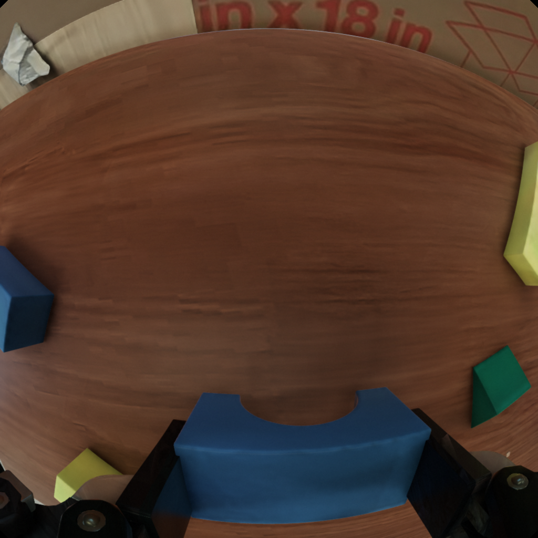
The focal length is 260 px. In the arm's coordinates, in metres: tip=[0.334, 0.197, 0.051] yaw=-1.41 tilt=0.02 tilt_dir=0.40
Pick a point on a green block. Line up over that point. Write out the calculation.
Green block: at (498, 390)
Where the gripper would land: (292, 404)
Offset right in the picture ≈ 0.100 m
Offset up in the picture ≈ -0.004 m
Picture right, in the arm's axes = (cos(yaw), sin(yaw)) = (cos(-1.41), sin(-1.41)) = (0.160, -0.987)
Picture up, in the arm's axes = (-sin(yaw), cos(yaw)) = (0.987, 0.160)
Move = offset right × picture right + offset up × picture up = 0.100 × (0.160, -0.987) + (-0.004) × (0.987, 0.160) = (0.012, -0.099) m
Target = tip + move = (0.334, 0.197) + (0.012, -0.099) = (0.346, 0.098) m
Length of the move = √(0.012² + (-0.099)²) = 0.100 m
Lined up before the move (within 0.02 m)? 0.100 ≥ 0.02, so no
